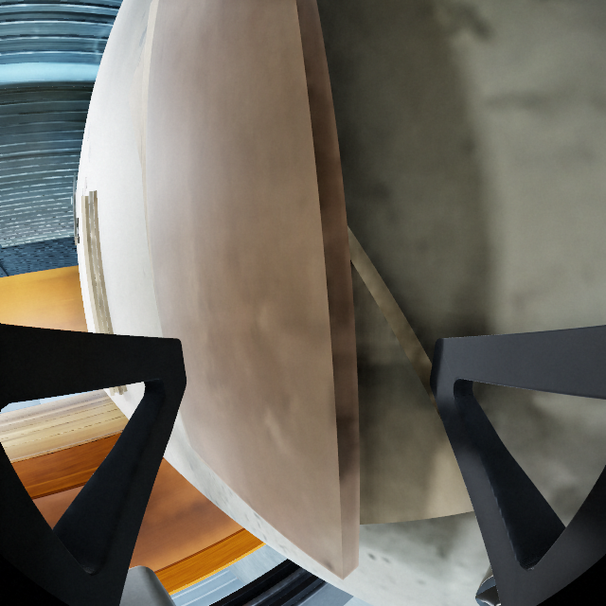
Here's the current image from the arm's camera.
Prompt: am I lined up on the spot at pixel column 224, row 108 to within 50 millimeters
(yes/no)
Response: No.

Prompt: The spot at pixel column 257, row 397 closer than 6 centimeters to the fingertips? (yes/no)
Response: Yes.

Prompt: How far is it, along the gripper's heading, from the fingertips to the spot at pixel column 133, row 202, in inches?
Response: 10.6

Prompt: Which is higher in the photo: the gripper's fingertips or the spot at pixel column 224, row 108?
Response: The spot at pixel column 224, row 108.

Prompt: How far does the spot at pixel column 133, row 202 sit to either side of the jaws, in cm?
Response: left by 20.8

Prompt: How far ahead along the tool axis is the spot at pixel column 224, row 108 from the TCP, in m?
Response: 0.037

